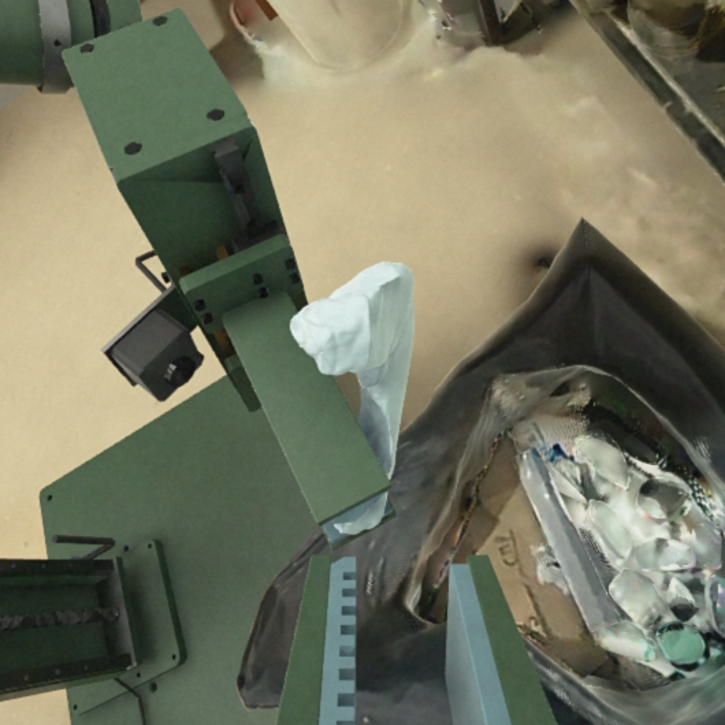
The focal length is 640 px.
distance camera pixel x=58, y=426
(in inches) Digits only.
56
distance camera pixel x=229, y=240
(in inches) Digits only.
8
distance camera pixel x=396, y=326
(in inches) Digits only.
7
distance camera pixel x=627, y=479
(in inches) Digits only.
24
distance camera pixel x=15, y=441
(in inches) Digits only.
58
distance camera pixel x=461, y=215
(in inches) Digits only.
45
